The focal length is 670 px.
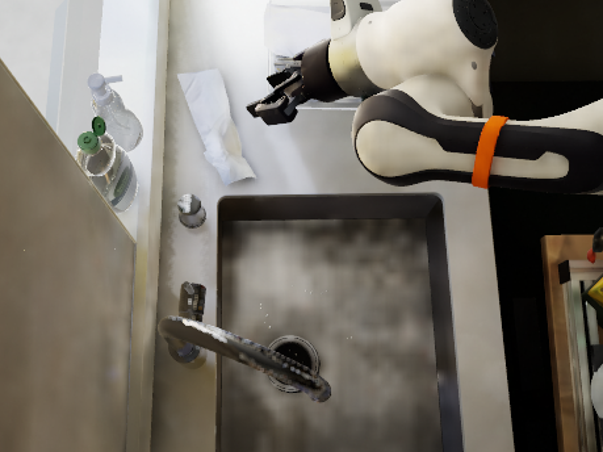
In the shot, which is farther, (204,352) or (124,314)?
(204,352)

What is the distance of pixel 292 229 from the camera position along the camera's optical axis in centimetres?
135.8

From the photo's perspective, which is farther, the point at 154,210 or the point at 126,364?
the point at 154,210

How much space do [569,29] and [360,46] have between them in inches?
73.20

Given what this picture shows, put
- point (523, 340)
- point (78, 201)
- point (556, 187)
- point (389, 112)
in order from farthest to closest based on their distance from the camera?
point (523, 340)
point (78, 201)
point (389, 112)
point (556, 187)

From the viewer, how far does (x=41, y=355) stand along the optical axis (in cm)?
61.8

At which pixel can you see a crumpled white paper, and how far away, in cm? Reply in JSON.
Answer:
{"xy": [214, 104], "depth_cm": 122.8}

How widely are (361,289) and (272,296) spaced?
0.585 ft

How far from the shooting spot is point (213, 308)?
114.5 cm

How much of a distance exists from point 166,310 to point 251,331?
21.8 centimetres

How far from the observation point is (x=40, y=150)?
2.049ft

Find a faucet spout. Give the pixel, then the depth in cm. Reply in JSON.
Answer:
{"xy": [180, 338], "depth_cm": 78.3}

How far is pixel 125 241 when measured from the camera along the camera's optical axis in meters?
1.00

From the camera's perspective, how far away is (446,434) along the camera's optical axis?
123.0 cm

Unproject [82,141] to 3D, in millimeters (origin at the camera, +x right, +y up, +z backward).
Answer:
(-295, 114, -880)

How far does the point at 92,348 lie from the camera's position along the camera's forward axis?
0.80 m

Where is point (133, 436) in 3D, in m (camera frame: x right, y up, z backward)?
(-0.254, -0.318, -0.984)

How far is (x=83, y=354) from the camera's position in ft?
2.49

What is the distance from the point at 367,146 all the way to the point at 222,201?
594mm
